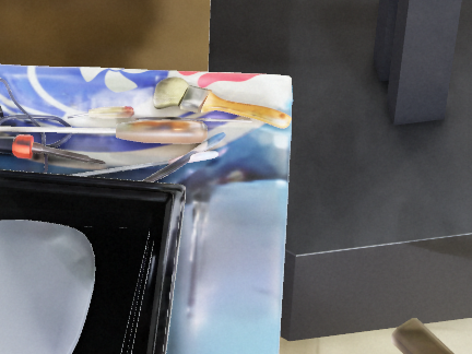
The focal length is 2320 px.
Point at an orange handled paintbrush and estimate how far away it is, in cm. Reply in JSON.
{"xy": [197, 101], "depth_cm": 299.3}
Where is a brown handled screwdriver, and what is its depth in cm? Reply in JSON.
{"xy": [126, 131], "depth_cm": 294.8}
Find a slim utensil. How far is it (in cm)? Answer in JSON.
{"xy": [176, 165], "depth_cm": 292.3}
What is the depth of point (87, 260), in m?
2.79
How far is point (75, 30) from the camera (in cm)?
331.0
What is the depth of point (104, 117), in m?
2.98
